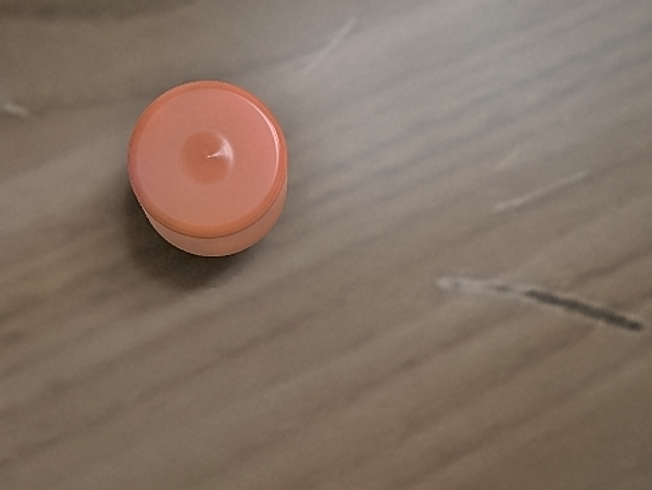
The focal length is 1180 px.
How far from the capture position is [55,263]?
213 millimetres

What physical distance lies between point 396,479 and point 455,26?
8.5cm

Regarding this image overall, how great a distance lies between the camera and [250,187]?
192mm

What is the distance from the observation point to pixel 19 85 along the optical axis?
0.711 ft

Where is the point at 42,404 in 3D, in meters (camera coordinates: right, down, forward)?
(-0.051, 0.029, 0.210)

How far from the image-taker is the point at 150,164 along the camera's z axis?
192 mm

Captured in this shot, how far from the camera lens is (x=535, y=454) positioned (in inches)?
8.42

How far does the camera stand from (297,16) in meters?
0.221

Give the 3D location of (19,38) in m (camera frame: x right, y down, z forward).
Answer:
(-0.057, -0.039, 0.218)

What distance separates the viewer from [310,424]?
0.697 feet

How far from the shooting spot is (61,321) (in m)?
0.212

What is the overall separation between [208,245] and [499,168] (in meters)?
0.058

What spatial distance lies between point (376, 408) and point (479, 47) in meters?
0.070

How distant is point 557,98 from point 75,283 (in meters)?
0.095

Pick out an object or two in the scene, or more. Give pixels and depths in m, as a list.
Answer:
- orange cap (177, 176): 0.192 m
